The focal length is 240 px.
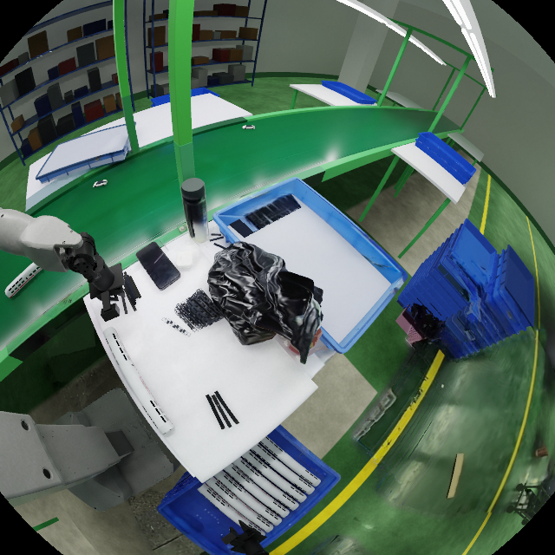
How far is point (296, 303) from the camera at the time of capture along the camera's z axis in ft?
1.640

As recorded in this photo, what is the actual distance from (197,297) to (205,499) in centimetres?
72.8

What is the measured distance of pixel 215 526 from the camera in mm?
509

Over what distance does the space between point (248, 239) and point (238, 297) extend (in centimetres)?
28.2

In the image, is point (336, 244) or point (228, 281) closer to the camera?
point (228, 281)

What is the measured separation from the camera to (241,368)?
1.850 feet

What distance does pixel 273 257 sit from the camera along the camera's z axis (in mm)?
586

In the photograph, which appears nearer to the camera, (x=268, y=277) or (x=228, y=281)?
(x=268, y=277)

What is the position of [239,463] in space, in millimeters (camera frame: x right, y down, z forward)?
(-126, 624, 636)

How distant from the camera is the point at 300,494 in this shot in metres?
0.600

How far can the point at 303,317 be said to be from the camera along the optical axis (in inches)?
18.85

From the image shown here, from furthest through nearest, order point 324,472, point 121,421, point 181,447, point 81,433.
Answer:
point 121,421 → point 324,472 → point 81,433 → point 181,447

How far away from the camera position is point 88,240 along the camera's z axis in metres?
0.387

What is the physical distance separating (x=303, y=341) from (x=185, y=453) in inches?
15.47

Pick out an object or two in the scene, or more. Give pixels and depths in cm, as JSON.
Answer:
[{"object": "white train shell", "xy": [264, 495], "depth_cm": 58.7}, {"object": "blue tray", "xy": [323, 238], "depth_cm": 83.4}, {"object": "black smartphone", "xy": [160, 277], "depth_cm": 63.4}, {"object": "black plastic bag", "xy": [279, 300], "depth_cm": 49.4}]

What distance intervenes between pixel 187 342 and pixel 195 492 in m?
0.588

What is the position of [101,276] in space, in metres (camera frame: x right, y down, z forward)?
(-0.392, -0.003, 0.441)

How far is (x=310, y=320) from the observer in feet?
1.542
